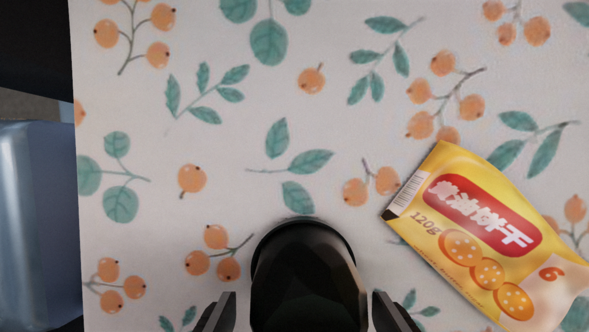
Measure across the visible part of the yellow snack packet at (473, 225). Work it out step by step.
Physical span: about 15.3 cm
Edge pixels: (416, 171), (566, 314)
Span in the image = sqrt((566 - 416)^2 + (314 - 171)^2) = 207 px
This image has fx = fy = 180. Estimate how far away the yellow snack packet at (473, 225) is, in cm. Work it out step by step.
Depth = focal length * physical span / span in the image = 180 * 15.3 / 207 = 13.3 cm
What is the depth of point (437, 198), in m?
0.14
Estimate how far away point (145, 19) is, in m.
0.15
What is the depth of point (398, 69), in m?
0.15
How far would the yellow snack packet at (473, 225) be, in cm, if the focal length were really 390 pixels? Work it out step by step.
Depth = focal length * physical span / span in the image = 390 * 15.3 / 207 = 28.8 cm
